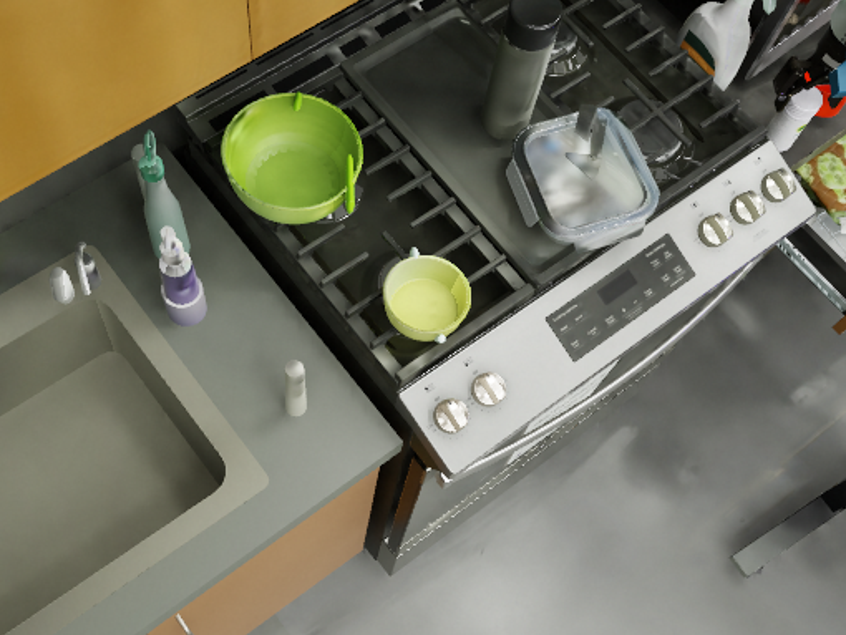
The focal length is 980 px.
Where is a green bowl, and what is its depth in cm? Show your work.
Location: (277, 140)
Endpoints: (222, 158), (363, 158)
Size in pixels = 363 - 222 = 141 px
True size ≈ 19.9 cm
Distance from the camera = focal length × true size / size in pixels = 980 × 19.9 / 141 = 138.3 cm
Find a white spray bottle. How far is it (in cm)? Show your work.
Location: (709, 37)
Endpoints: (696, 64), (751, 6)
Size in pixels = √((751 - 696)² + (64 - 6)²) = 80 px
True size ≈ 12.4 cm
Distance from the camera = focal length × true size / size in pixels = 980 × 12.4 / 80 = 151.9 cm
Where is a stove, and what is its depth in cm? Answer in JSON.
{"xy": [390, 363], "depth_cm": 138.3}
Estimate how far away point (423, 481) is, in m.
1.523
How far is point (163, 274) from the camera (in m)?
1.359
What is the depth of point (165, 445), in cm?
158.3
